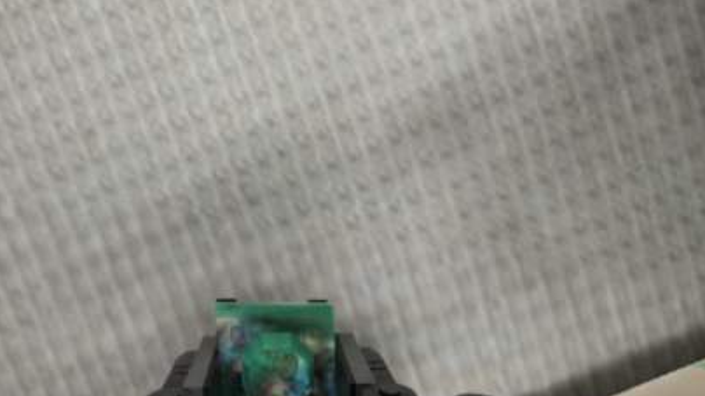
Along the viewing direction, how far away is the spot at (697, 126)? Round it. About 20 cm.
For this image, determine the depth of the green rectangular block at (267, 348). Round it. About 13 cm.
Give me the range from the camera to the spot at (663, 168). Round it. About 20 cm.
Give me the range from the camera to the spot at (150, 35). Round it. About 16 cm.
